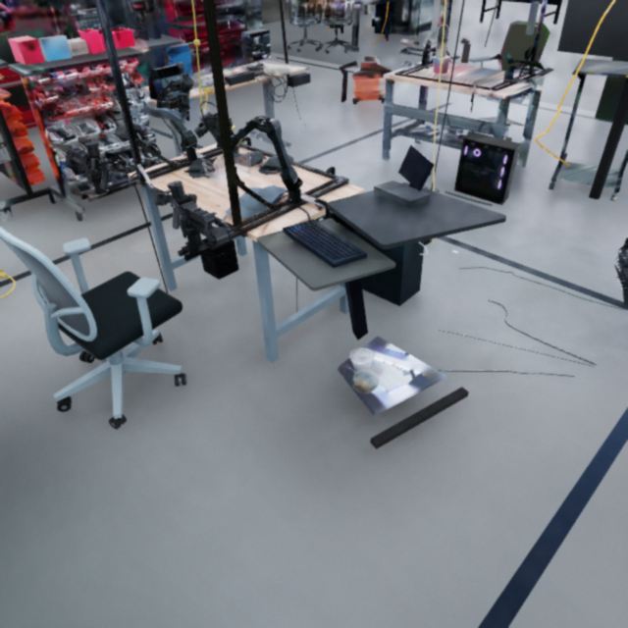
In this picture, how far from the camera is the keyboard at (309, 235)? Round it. 2.2m
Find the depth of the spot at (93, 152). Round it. 2.6m
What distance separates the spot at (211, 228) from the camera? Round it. 2.1m
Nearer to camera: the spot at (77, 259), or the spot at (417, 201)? the spot at (417, 201)
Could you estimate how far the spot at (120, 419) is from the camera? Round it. 2.5m
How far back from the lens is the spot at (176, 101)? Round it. 2.8m
